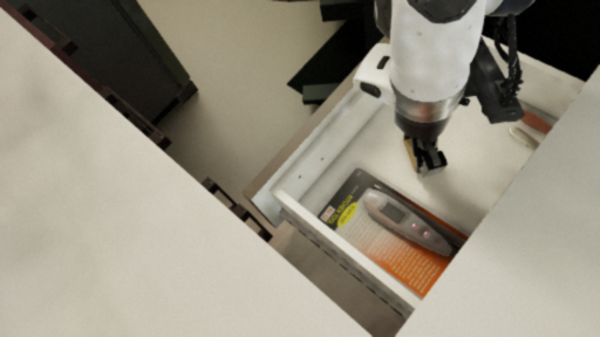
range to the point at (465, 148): 27 inches.
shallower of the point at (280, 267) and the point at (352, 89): The point at (280, 267).
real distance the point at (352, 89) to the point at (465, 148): 8 inches.
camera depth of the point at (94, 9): 49 inches.
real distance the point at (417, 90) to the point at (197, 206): 12 inches.
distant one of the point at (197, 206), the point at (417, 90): The point at (197, 206).
